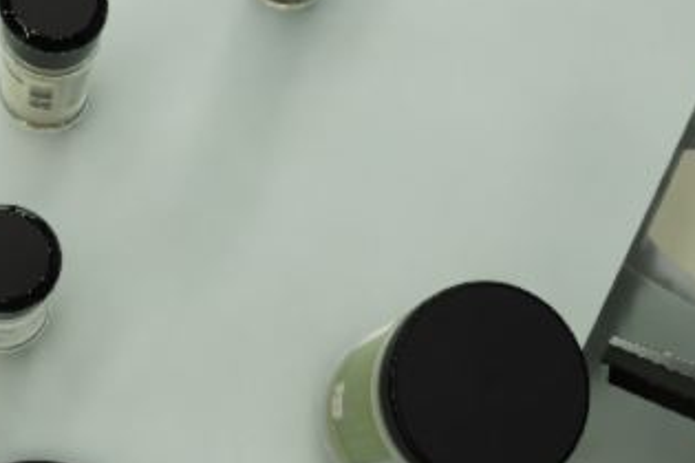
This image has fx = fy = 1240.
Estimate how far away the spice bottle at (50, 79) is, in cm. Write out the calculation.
Actual size ≈ 3.6 cm
Edges: (0, 73), (87, 85)
Size in pixels = sqrt((87 - 0)^2 + (85 - 73)^2) = 88 px
Distance from the camera = focal length * actual size / size in pixels = 1240 * 3.6 / 88 = 50.7 cm
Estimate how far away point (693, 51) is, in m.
0.701
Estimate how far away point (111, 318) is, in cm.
56.4
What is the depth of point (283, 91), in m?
0.614
